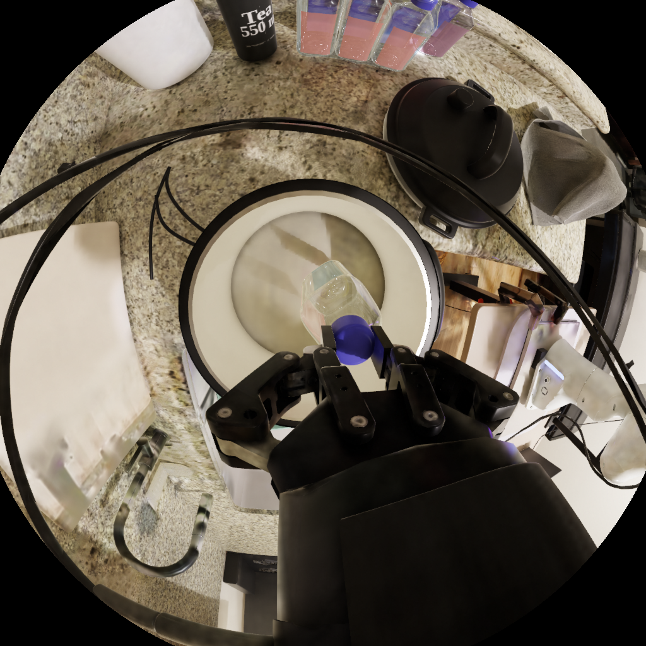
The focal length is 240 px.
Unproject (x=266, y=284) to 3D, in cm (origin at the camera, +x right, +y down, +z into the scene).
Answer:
(-7.8, -5.3, 33.0)

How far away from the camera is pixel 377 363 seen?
0.493 ft

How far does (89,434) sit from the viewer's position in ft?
0.809

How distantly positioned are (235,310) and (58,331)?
0.948 ft

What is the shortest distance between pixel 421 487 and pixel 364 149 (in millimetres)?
407

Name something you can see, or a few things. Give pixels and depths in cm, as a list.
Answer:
- water bottle (328, 289): 19.3 cm
- grey towel (551, 166): 26.9 cm

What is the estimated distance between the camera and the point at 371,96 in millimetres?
271

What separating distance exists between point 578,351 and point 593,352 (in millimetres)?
572

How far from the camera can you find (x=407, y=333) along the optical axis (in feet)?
0.876

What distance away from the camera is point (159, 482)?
1.615ft

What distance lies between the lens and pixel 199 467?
53.2cm

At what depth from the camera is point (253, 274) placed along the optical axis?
323 mm

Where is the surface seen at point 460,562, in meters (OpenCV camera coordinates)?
(0.017, 0.030, 0.017)

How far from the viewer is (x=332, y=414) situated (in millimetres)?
86

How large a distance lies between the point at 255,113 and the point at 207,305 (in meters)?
0.308

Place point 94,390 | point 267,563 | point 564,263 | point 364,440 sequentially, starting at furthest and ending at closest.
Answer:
point 267,563 > point 564,263 > point 94,390 > point 364,440

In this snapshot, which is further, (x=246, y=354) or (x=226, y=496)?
(x=226, y=496)

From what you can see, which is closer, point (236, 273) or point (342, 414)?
point (342, 414)
